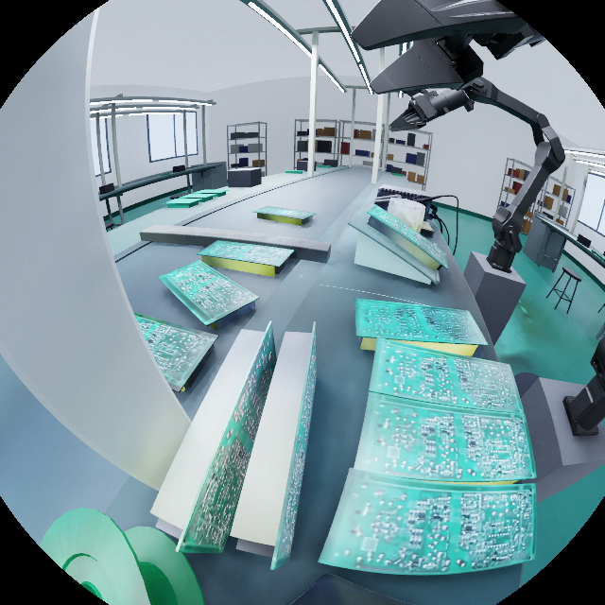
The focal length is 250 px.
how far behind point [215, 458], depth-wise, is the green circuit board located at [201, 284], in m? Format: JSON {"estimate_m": 0.245}
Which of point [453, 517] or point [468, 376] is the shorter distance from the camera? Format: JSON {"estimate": "point [453, 517]"}
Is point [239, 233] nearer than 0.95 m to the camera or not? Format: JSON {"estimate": true}
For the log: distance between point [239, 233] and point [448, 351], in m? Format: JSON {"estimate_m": 0.459}
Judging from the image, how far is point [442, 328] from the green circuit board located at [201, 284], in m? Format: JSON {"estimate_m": 0.344}
